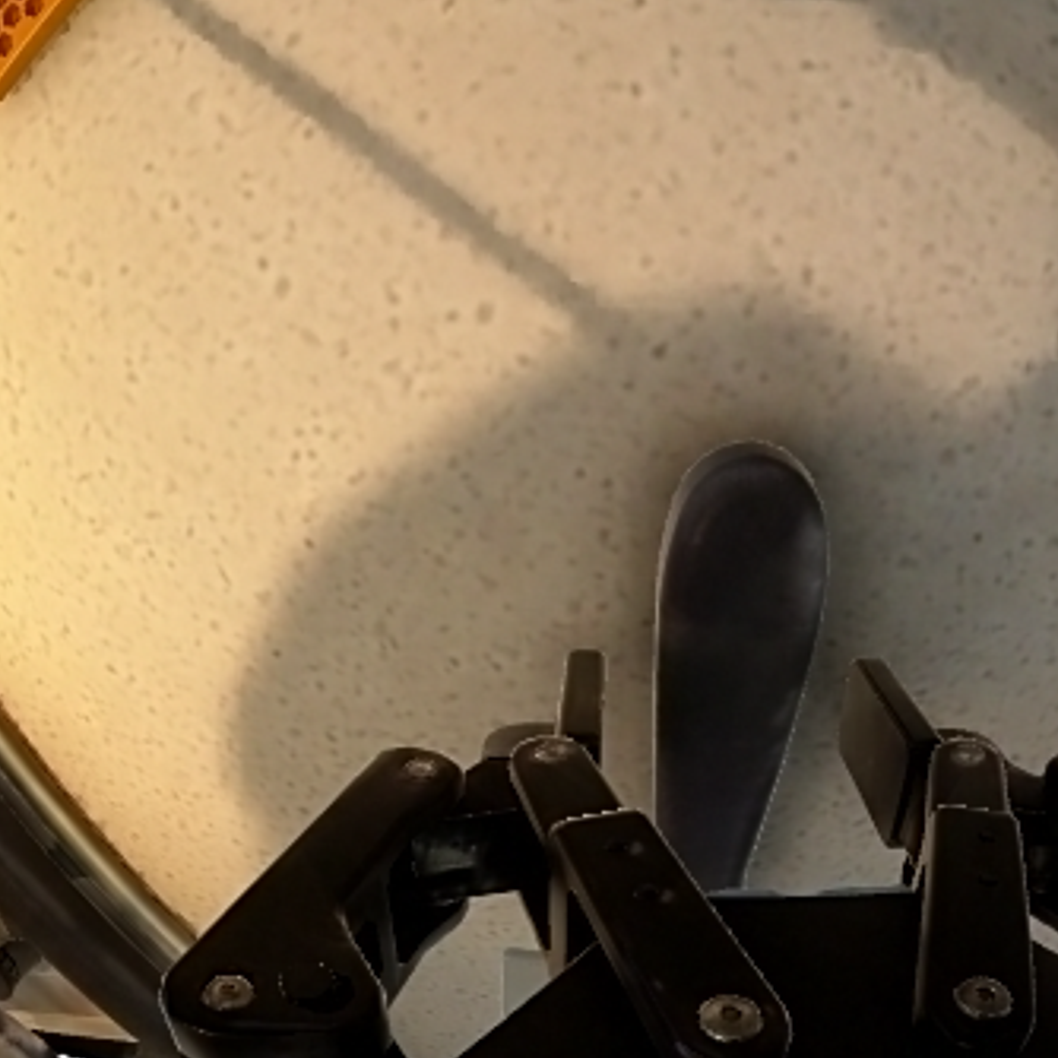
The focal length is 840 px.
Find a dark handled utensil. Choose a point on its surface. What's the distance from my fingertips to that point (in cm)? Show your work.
Where the fingertips would meet: at (723, 693), depth ~ 16.9 cm
Dark handled utensil: at (726, 673), depth ~ 15.5 cm
Ahead = object depth - fingertip depth = 15.5 - 16.9 = -1.4 cm
Right of the fingertips ~ -0.1 cm
Down from the fingertips ~ -0.7 cm
Straight-line distance = sqrt(ahead**2 + right**2 + down**2) = sqrt((-1.4)**2 + (-0.1)**2 + (-0.7)**2) = 1.6 cm
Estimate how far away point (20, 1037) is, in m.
0.191
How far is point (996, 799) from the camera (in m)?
0.107
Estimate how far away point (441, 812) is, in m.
0.108
